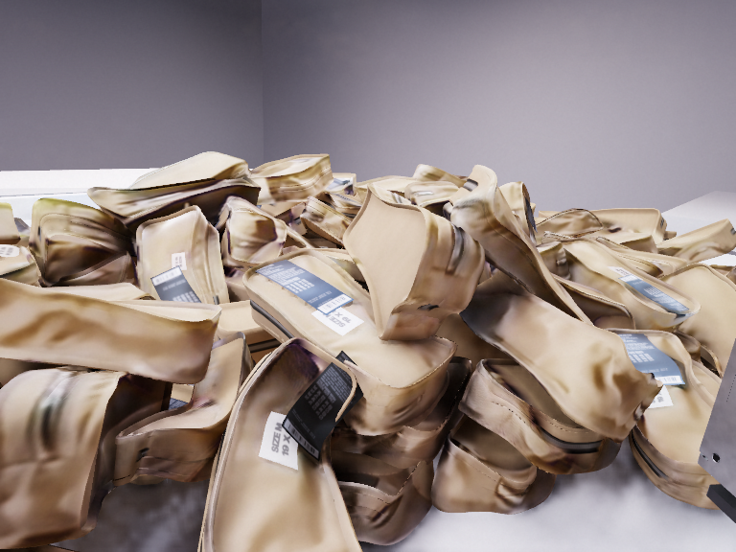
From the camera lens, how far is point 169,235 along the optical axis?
0.585m

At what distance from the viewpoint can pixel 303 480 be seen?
0.969 ft

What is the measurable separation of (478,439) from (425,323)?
0.367ft

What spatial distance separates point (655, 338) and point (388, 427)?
34.7 cm

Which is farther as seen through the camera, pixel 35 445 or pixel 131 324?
pixel 131 324

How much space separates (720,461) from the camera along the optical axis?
22.4 centimetres

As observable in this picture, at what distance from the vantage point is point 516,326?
0.365 m

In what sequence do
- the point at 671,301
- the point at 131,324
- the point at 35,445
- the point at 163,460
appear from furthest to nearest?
the point at 671,301 → the point at 131,324 → the point at 163,460 → the point at 35,445

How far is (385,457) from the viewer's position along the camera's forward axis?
0.355m

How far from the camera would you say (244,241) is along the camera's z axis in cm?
58.5

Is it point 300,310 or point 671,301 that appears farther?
point 671,301

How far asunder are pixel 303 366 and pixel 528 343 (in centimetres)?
17.4

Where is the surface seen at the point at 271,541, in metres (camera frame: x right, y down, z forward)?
(-0.053, 0.146, 0.250)

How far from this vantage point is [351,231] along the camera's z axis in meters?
0.480

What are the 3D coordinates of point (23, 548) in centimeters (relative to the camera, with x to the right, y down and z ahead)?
(-19.5, 15.4, 25.7)

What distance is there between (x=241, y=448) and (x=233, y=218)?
0.379 meters

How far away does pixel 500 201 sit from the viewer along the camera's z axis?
0.348m
